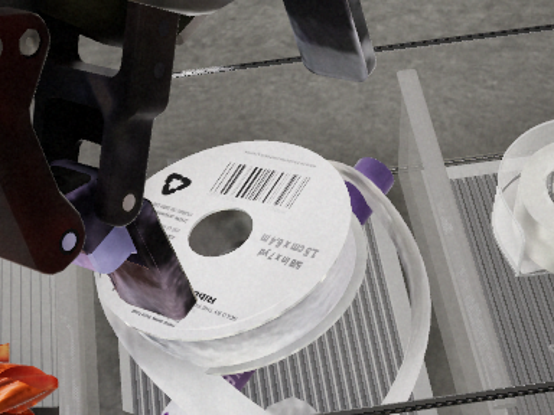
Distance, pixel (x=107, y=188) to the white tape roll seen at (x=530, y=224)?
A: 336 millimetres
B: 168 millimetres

B

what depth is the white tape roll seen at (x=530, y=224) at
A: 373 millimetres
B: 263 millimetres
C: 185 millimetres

A

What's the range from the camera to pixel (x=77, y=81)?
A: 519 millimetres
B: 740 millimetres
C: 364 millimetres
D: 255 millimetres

D

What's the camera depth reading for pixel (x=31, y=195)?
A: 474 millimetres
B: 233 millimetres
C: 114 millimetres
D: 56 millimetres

B

